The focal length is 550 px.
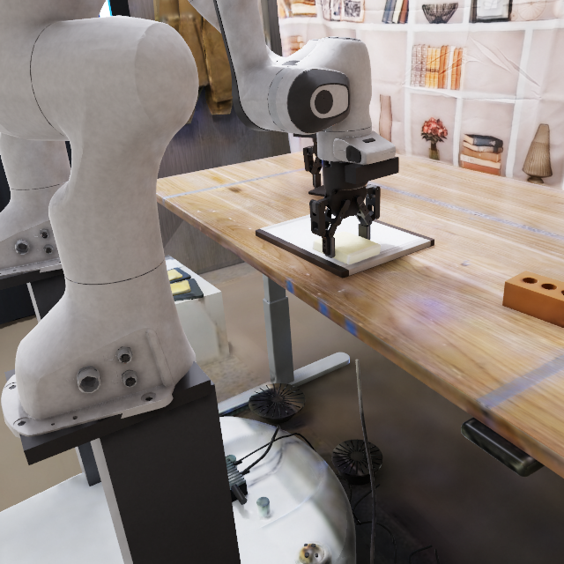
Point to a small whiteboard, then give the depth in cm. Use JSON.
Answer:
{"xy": [302, 237], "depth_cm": 105.2}

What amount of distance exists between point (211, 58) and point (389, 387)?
1.80m

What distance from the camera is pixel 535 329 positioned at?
0.72 metres

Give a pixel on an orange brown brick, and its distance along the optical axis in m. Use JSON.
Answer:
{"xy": [519, 291], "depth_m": 0.751}

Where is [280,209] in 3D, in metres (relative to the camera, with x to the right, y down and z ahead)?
(-0.003, -0.167, 1.264)

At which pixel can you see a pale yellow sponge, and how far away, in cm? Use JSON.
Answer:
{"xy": [366, 248], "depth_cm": 93.6}

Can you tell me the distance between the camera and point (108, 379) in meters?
0.60

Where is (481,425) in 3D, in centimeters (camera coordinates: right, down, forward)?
(21.6, 15.5, 59.5)

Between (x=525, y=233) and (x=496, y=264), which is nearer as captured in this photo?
(x=496, y=264)

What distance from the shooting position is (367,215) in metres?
0.96

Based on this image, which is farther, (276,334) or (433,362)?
(276,334)

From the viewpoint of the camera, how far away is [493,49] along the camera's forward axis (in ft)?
4.32

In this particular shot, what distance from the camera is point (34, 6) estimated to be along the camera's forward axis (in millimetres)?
501

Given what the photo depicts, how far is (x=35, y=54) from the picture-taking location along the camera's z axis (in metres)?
0.49

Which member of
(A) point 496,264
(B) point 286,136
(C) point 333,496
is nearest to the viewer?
(A) point 496,264

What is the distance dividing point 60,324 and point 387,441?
1421 millimetres

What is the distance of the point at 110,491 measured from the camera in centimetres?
68.1

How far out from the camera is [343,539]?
41.64 inches

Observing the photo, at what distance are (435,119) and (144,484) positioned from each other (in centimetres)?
125.3

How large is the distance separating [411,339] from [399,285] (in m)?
0.17
